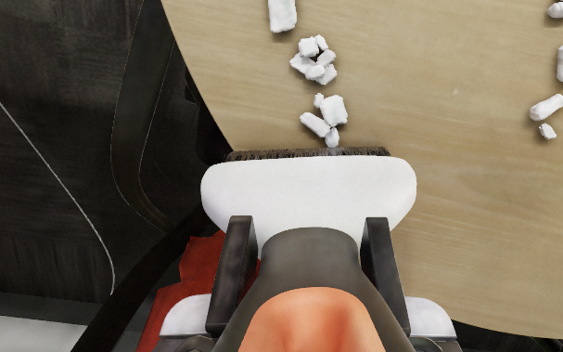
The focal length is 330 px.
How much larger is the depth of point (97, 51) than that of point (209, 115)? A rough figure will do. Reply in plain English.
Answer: How much farther point (97, 51) is than point (209, 115) from the camera: 18 inches.
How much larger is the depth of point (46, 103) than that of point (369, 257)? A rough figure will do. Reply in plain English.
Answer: How much farther point (46, 103) is than point (369, 257) from the camera: 39 inches.
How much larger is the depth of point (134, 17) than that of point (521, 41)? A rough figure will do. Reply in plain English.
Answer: How much farther point (134, 17) is than point (521, 41) from the camera: 28 inches.
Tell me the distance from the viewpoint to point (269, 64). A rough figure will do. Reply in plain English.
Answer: The range from the camera to point (269, 64) is 11 inches.
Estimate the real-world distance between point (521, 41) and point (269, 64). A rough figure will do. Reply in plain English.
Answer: The direct distance between point (521, 41) and point (269, 64) works out to 8 inches.
